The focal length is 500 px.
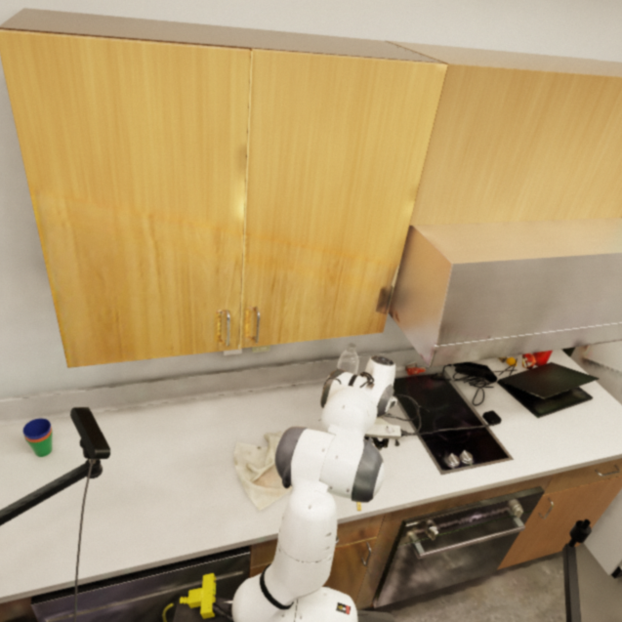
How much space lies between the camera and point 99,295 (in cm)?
118.3

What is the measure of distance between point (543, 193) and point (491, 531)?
1.324m

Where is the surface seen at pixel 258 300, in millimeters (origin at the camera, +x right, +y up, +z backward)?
(-142, 29, -1336)

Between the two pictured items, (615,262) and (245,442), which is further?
(245,442)

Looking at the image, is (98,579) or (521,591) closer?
(98,579)

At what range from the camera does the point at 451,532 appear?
1.859 metres

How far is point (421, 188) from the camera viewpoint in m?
1.292

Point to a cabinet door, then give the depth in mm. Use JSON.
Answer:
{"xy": [103, 130], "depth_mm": 983}

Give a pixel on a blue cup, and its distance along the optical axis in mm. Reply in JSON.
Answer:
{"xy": [36, 427], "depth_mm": 1617}

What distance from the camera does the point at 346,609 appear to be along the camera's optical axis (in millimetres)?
991

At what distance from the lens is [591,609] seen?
2286 mm

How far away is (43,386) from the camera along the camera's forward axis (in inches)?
67.03

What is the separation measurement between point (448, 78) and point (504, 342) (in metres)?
0.695

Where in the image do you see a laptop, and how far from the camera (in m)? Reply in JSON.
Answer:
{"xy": [539, 386], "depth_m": 2.087}

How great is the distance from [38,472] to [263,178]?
1.193 m

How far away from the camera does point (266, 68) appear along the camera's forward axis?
1.011 m

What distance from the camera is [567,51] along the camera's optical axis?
1575 mm

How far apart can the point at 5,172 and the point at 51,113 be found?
0.463m

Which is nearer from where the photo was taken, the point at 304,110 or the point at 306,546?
the point at 306,546

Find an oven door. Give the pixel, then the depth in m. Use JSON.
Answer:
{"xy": [422, 560], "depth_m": 1.926}

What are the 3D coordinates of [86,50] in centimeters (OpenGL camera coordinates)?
(-40.6, 47.2, -89.9)
